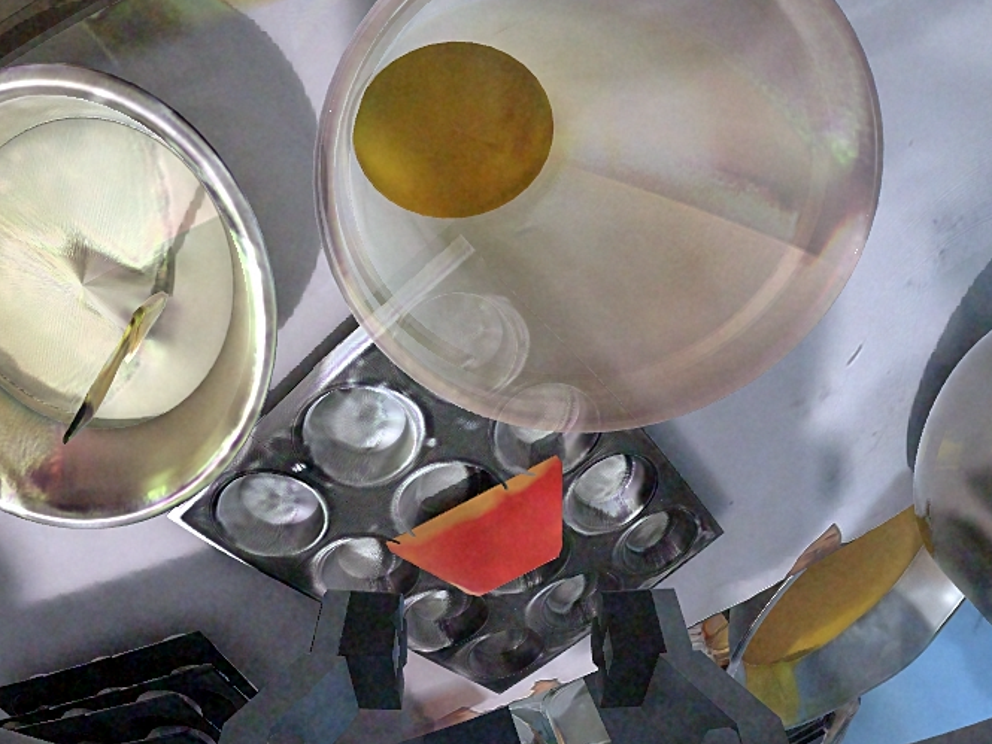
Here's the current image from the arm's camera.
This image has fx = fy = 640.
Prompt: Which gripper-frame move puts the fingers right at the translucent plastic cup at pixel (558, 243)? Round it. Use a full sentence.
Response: To bring the fingertips to the translucent plastic cup at pixel (558, 243), the gripper must move 3 cm to the right, 2 cm up and 17 cm forward.

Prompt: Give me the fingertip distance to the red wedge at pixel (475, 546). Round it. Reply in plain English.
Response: Straight-line range from the fingertips to the red wedge at pixel (475, 546): 32 cm.

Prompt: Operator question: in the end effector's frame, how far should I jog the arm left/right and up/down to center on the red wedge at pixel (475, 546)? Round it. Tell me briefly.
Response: It's 1 cm to the left and 21 cm down.

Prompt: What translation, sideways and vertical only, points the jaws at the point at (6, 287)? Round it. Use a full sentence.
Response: To point right at the point at (6, 287), I need to shift 25 cm to the left and 1 cm up.

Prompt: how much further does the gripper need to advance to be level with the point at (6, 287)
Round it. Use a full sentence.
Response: Depth-wise, along the approach, the point at (6, 287) lies in front of the fingers by 18 cm.

